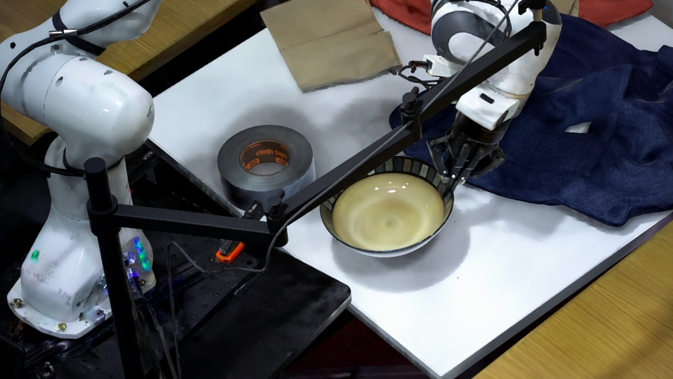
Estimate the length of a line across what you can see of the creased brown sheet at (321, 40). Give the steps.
Real size ~ 17.0 cm
Opposite edges: (282, 57), (376, 19)
Apparent size = sqrt((376 - 282)**2 + (57 - 19)**2) = 101 px
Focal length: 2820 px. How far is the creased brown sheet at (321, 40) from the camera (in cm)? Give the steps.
Depth = focal length * real size / apparent size = 2820 * 17.0 / 101 = 474.7 cm
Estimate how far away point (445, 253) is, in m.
4.228
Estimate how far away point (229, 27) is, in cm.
568.3
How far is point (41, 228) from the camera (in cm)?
420.0
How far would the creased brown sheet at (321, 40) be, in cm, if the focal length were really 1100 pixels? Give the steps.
Depth = focal length * real size / apparent size = 1100 * 17.0 / 101 = 185.1 cm
